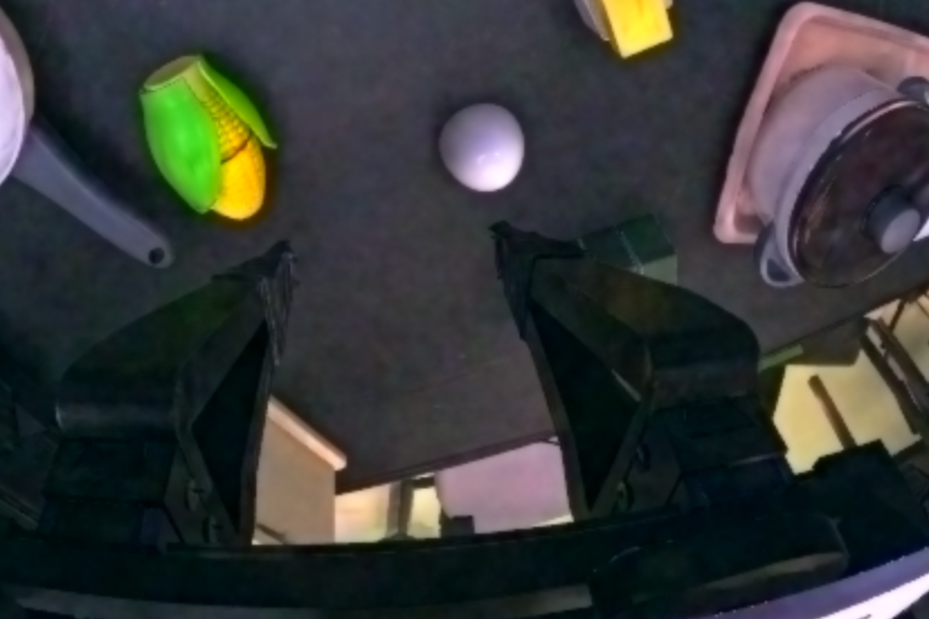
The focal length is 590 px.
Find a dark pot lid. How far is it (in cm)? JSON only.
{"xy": [858, 237], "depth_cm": 23.2}
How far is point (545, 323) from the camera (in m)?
0.132
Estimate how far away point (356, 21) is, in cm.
23.3
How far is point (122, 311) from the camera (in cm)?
33.5
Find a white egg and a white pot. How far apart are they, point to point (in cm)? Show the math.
White egg: at (468, 140), depth ≈ 25.0 cm
White pot: at (781, 158), depth ≈ 23.9 cm
Offset in the image plane ≈ 15.8 cm
Depth offset = 25.0 − 23.9 = 1.1 cm
Distance = √(offset in the image plane² + depth offset²) = √(15.8² + 1.1²) = 15.8 cm
